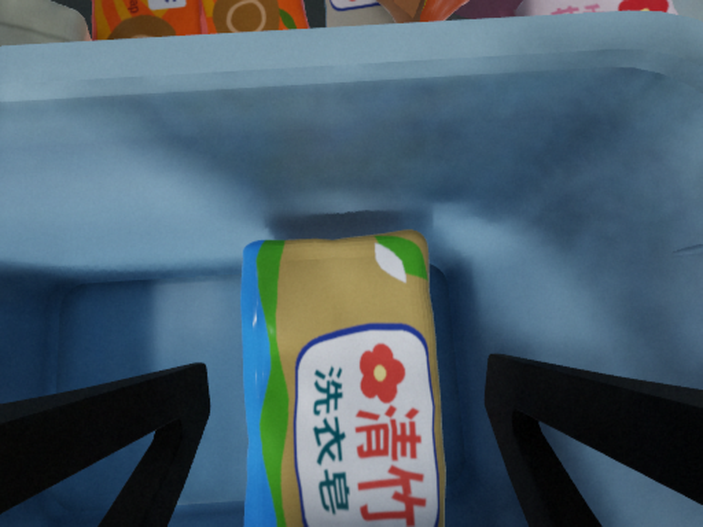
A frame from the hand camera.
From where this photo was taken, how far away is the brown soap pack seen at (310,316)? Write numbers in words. One hundred twelve millimetres
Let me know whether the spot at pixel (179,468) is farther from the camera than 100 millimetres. No
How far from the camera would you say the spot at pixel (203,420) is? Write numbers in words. Eighty-seven millimetres
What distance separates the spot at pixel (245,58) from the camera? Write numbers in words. Sixty-three millimetres
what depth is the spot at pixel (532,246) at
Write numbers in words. One hundred thirty-two millimetres
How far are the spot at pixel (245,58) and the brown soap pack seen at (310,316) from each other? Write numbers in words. Seventy-three millimetres
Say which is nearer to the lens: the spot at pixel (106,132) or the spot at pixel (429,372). The spot at pixel (106,132)
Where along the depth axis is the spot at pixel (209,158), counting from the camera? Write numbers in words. Eighty-eight millimetres
